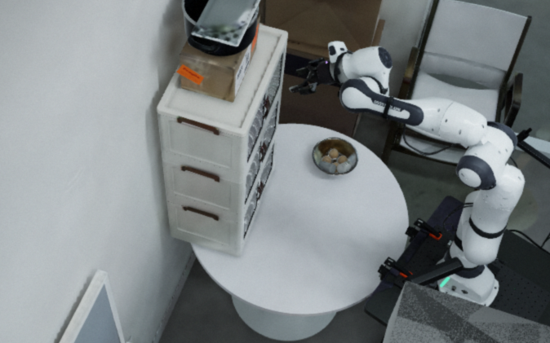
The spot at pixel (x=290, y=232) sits 3.15 metres from the camera.
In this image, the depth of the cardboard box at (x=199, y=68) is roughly 2.39 metres.
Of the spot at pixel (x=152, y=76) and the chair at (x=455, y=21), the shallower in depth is the spot at pixel (x=152, y=76).
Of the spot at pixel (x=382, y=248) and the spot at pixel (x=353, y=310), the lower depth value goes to the spot at pixel (x=382, y=248).
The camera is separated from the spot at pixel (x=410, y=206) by 4.14 metres.
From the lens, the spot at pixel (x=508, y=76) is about 3.86 metres away.
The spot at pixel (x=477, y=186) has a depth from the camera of 2.21 metres.
